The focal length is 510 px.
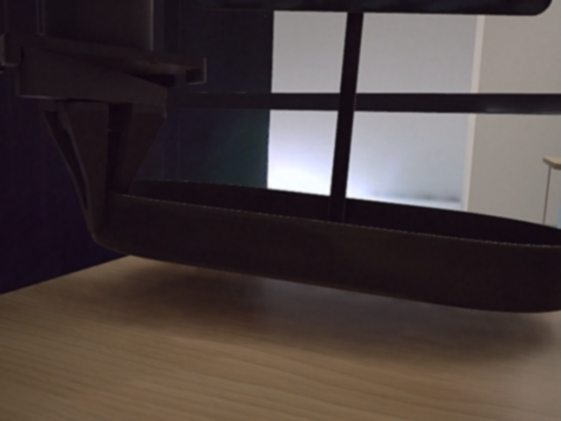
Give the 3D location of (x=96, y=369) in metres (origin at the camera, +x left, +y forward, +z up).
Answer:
(0.079, 0.220, -0.068)

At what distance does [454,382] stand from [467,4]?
0.248 m

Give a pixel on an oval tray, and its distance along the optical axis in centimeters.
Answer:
(229, 217), 25.7 centimeters

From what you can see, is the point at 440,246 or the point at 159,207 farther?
the point at 159,207

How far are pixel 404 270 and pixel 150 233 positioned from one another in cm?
13.1

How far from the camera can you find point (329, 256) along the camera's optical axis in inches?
9.71

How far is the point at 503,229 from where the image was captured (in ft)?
1.168

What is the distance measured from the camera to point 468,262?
0.762 ft

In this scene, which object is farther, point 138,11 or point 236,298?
point 236,298

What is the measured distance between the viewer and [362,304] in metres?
0.316

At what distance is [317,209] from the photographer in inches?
15.84

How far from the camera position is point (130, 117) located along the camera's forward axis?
26.7cm

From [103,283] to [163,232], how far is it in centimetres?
9.9

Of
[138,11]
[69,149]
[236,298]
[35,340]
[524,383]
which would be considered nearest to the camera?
[524,383]

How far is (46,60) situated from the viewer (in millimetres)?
239

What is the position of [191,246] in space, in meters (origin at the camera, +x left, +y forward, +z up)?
(0.046, 0.264, -0.019)

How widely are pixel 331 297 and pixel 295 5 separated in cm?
21.1

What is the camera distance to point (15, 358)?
22.8 cm
